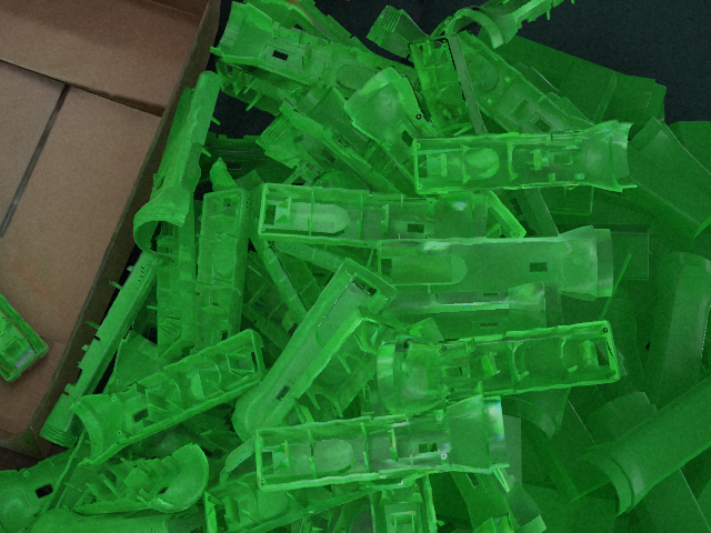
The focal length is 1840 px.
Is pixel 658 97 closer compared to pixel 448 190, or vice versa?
pixel 448 190

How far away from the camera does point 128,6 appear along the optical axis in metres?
1.562

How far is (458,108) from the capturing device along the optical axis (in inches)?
54.71

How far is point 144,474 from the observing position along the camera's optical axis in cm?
131.5

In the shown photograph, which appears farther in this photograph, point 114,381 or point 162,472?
point 114,381

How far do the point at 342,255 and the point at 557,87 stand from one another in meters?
0.301

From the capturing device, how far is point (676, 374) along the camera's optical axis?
1.378 metres

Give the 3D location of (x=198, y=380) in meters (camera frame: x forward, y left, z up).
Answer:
(1.330, 0.114, -0.082)

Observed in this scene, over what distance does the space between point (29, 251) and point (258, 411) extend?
0.310 m

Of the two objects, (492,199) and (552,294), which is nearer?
(552,294)

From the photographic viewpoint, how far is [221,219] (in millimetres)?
1384

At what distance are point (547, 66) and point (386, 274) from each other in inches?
12.50

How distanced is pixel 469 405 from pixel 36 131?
50.9cm

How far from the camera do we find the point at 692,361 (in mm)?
1390

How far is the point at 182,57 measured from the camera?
1.545 metres

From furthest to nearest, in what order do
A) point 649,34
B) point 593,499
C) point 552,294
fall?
point 649,34
point 593,499
point 552,294

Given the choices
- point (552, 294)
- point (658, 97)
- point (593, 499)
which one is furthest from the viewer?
point (658, 97)

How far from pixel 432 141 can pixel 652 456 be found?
0.905 feet

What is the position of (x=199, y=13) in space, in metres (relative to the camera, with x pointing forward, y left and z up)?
(1.567, 0.133, 0.215)

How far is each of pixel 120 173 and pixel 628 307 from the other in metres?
0.431

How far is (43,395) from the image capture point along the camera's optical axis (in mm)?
1373

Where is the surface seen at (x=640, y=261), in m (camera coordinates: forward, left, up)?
(1.408, -0.217, 0.004)

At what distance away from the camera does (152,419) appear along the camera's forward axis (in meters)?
1.346
